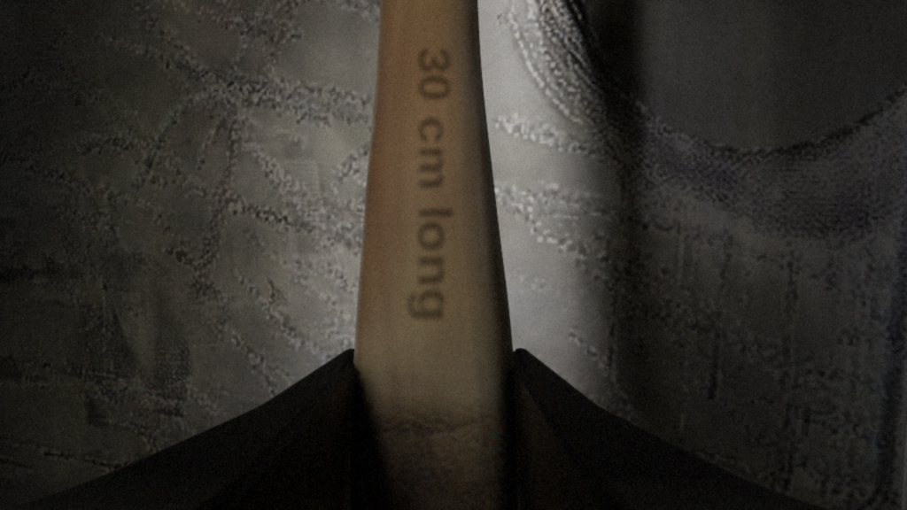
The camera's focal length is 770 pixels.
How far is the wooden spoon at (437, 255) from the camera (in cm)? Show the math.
Real size ≈ 2.1 cm
Edge pixels: (360, 255), (502, 255)
Size in pixels = 502 - 360 = 142 px
Distance from the camera = focal length × real size / size in pixels = 770 × 2.1 / 142 = 11.4 cm
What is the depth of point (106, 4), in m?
0.234
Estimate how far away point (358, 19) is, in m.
0.205
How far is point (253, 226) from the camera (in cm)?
21.3
